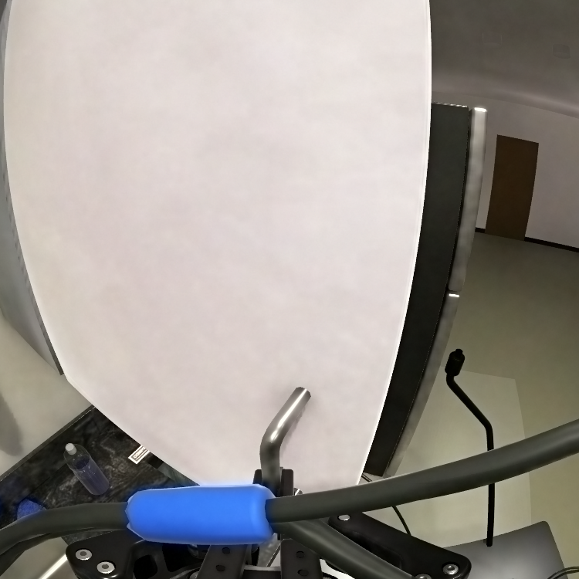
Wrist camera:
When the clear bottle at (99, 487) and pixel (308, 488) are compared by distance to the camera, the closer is pixel (308, 488).
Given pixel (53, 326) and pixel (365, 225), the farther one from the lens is pixel (53, 326).
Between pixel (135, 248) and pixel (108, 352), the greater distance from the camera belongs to pixel (108, 352).
